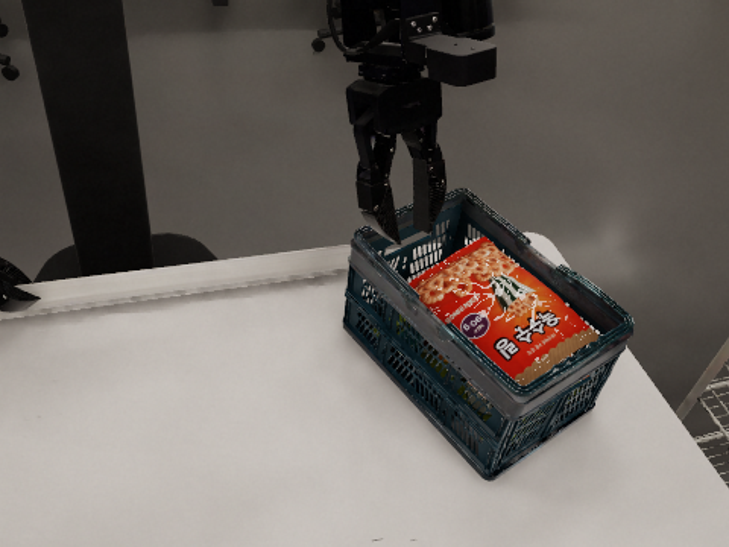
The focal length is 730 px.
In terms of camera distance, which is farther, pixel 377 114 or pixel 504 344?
pixel 504 344

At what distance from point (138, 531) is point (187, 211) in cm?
166.1

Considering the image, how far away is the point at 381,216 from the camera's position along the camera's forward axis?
757 mm

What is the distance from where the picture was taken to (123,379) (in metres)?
0.910

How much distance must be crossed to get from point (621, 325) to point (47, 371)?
692mm

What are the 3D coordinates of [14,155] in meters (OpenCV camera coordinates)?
(-1.159, -0.390, 2.458)

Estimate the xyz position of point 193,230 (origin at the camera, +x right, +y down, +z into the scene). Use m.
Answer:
(-0.527, -0.134, 2.270)

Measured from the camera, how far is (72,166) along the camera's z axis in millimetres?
1361

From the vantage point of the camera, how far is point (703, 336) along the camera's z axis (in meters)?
2.136

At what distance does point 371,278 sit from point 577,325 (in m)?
0.253

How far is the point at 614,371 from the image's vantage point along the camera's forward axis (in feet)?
3.272

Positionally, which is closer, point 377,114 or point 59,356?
point 377,114

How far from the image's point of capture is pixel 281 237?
2.283 m

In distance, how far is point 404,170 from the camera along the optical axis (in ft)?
8.577

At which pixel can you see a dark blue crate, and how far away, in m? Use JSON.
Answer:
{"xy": [463, 354], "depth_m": 0.788}

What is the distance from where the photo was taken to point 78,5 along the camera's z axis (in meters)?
1.164

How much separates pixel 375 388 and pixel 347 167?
1.739m

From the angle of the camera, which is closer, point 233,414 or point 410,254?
point 233,414
